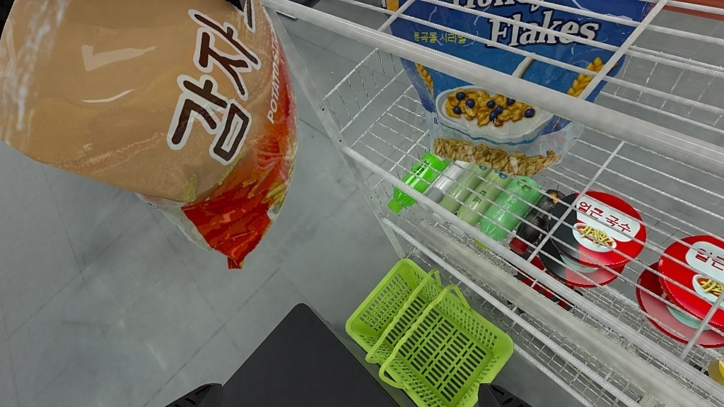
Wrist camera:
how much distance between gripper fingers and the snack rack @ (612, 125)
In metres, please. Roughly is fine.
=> approx. 0.17 metres
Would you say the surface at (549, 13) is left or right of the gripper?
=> right
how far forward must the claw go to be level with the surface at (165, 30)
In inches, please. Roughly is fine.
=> approx. 1 inch
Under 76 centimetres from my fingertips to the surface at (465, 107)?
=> yes
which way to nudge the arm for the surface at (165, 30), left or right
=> left
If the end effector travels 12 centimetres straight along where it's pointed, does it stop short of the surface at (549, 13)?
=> yes
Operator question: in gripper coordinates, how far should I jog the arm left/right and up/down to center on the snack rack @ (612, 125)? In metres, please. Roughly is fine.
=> 0.14 metres to the right, 0.07 metres up
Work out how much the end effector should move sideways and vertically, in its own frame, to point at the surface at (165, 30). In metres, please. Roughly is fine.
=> 0.07 metres to the left, 0.12 metres up
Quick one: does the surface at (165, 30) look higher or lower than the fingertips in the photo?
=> higher
